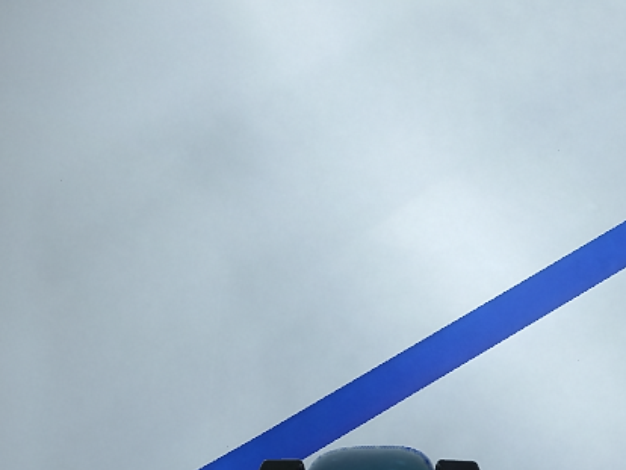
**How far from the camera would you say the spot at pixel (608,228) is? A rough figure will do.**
21 cm.

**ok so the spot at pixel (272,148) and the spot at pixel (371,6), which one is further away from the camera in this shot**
The spot at pixel (371,6).

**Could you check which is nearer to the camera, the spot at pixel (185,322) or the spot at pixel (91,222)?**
The spot at pixel (185,322).

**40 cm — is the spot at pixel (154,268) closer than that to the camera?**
Yes.

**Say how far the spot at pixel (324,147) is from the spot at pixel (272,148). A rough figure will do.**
5 cm.

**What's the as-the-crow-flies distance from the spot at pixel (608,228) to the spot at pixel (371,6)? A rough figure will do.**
34 cm.

